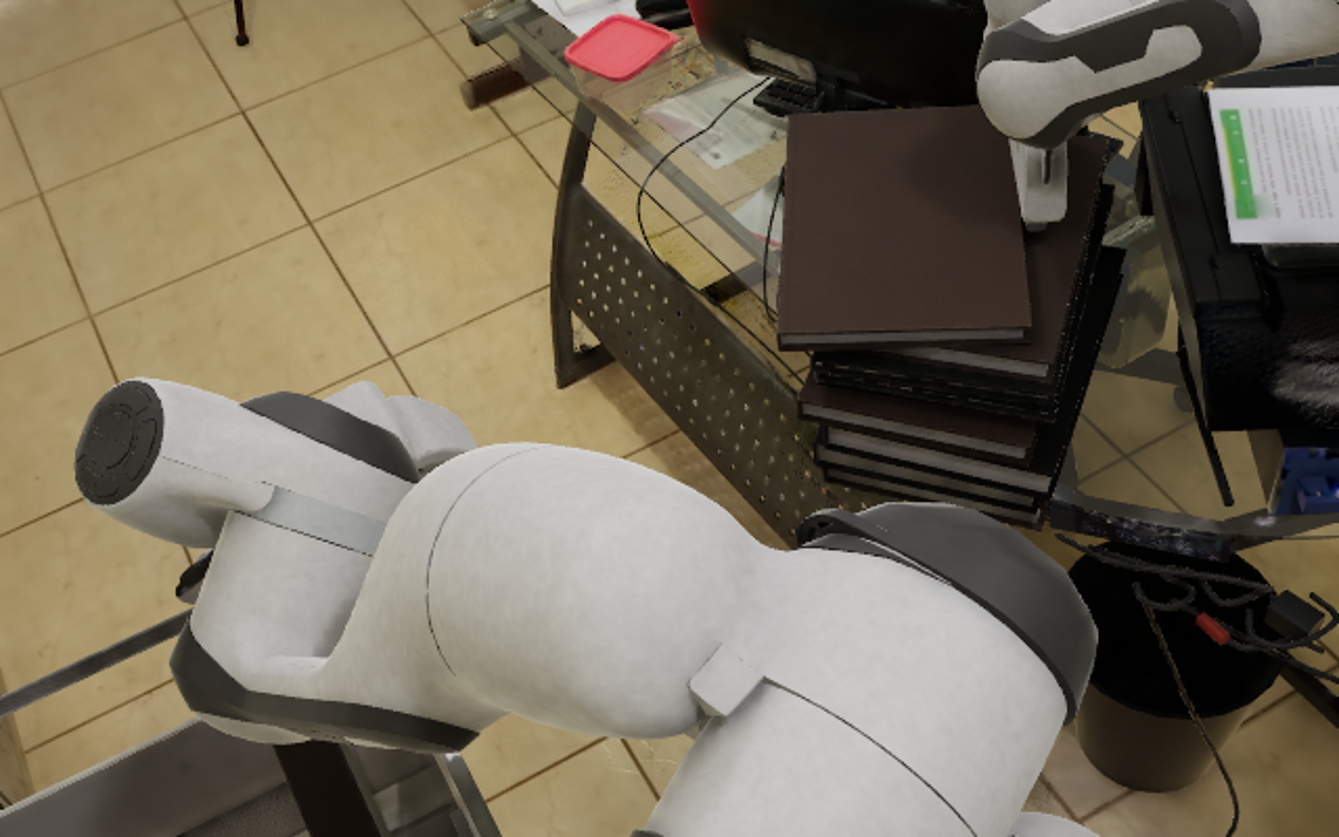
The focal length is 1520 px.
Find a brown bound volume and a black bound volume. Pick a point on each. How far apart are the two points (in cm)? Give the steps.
Brown bound volume: pixel (871, 245), depth ≈ 136.2 cm
Black bound volume: pixel (1009, 406), depth ≈ 132.0 cm
Offset across the image ≈ 18.4 cm
Depth offset = 136.2 - 132.0 = 4.2 cm
Total distance = √(offset across the image² + depth offset²) = √(18.4² + 4.2²) = 18.9 cm
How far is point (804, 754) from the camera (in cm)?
50.5
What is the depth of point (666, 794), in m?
0.536
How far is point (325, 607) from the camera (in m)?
0.794
